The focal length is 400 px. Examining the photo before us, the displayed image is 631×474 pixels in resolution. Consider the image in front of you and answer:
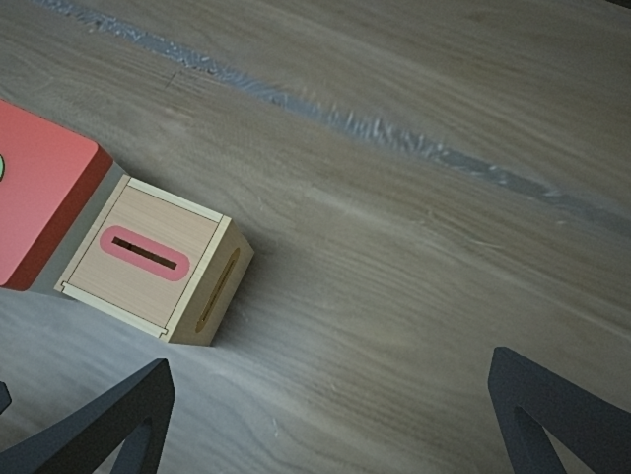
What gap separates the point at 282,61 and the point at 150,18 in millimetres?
151

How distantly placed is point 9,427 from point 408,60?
0.47m

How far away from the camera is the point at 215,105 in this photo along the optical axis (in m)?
0.39

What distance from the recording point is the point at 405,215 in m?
0.35

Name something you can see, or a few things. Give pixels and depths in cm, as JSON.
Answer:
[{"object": "wooden coin box", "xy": [163, 254], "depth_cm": 25.4}]

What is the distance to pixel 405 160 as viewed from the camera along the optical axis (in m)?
0.36

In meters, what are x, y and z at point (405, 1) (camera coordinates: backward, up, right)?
(-0.416, 0.244, 0.093)

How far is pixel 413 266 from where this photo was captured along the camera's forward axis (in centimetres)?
33.6

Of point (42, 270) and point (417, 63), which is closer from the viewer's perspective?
point (42, 270)

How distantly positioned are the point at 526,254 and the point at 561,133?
0.403 feet

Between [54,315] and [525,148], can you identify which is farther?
[525,148]

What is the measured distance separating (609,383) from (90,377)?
402 mm

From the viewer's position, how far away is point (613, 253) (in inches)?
13.16

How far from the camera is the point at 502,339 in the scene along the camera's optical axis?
317 mm

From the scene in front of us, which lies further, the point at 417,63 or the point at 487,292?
the point at 417,63

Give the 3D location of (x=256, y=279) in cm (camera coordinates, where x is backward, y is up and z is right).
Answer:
(-33.6, -3.6, -4.9)

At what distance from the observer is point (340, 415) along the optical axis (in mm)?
304

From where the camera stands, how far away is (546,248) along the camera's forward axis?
337mm
